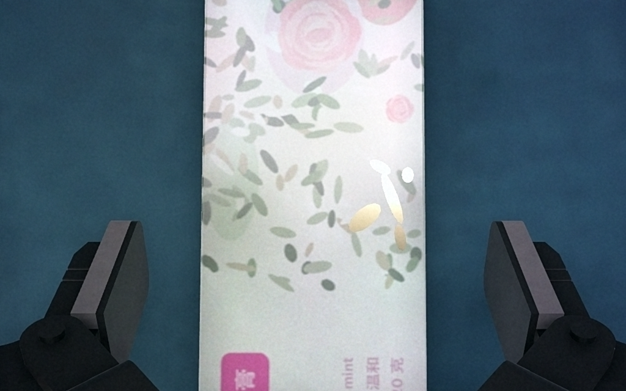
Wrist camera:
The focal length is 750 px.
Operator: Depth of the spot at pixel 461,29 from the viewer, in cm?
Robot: 24.0 centimetres
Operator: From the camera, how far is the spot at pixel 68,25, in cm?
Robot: 23.8 centimetres
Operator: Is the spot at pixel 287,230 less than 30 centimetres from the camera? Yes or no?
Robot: yes
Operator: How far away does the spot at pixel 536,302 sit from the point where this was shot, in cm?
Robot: 15.1 centimetres
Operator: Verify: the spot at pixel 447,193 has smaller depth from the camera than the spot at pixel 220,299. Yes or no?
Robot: no
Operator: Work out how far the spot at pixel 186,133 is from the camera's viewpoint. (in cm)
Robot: 23.6 centimetres
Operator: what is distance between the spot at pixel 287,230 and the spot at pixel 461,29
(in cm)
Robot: 9.7 centimetres
